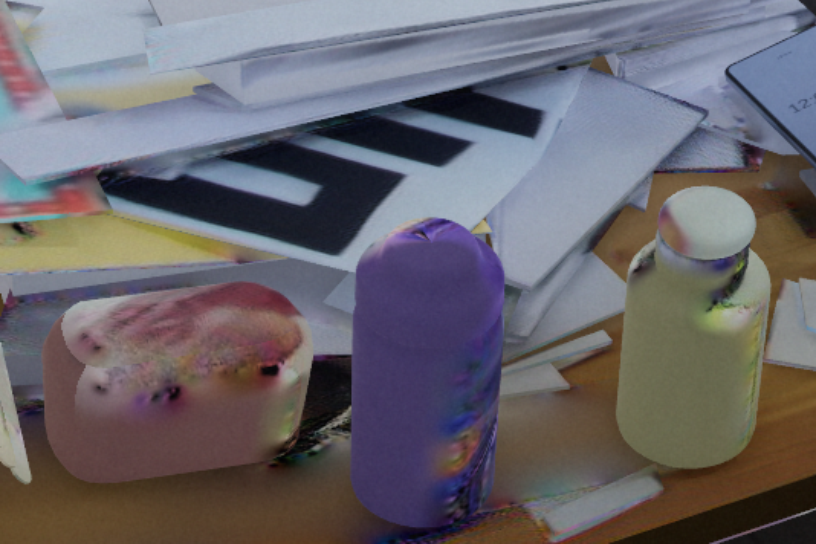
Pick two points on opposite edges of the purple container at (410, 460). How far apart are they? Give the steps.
Physical span ≈ 7.6 cm
Opposite edges: (351, 371), (501, 373)
Span in pixels = √((501 − 351)² + (373 − 371)²) = 150 px
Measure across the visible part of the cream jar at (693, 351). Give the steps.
Physical span ≈ 7.5 cm
Opposite edges: (622, 343), (762, 359)
Span in pixels = √((762 − 622)² + (359 − 343)²) = 141 px
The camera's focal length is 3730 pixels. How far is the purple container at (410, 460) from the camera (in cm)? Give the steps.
Distance = focal length × physical span / span in pixels = 3730 × 7.6 / 150 = 189.0 cm
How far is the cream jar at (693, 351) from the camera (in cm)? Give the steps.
Distance = focal length × physical span / span in pixels = 3730 × 7.5 / 141 = 198.4 cm
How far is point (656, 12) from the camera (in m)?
2.23
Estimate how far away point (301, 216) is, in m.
2.08
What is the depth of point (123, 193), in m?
2.07
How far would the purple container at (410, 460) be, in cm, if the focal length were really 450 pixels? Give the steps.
Distance = focal length × physical span / span in pixels = 450 × 7.6 / 150 = 22.8 cm
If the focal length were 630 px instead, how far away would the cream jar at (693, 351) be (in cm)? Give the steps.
Distance = focal length × physical span / span in pixels = 630 × 7.5 / 141 = 33.5 cm
